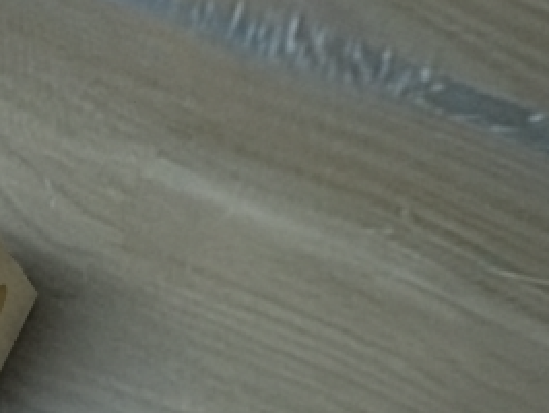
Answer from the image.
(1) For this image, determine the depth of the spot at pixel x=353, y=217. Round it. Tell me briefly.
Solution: Around 36 cm.
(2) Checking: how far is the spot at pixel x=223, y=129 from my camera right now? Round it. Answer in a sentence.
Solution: The spot at pixel x=223, y=129 sits about 37 cm away.
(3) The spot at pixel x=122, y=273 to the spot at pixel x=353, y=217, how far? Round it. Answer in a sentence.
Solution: My estimate is 10 cm.
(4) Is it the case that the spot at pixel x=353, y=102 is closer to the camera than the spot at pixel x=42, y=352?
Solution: No.
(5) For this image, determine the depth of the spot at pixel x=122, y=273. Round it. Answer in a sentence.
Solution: The spot at pixel x=122, y=273 sits about 34 cm away.
